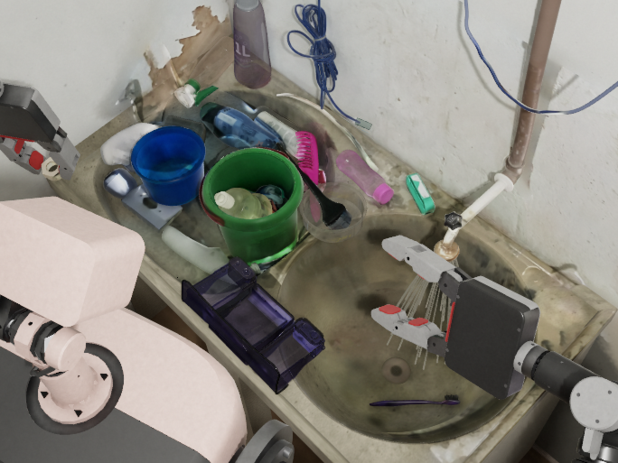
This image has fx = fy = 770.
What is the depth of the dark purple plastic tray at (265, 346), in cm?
150.5
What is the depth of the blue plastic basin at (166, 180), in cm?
174.5
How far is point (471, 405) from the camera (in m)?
1.564
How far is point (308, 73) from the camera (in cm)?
179.2
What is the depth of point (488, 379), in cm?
109.6
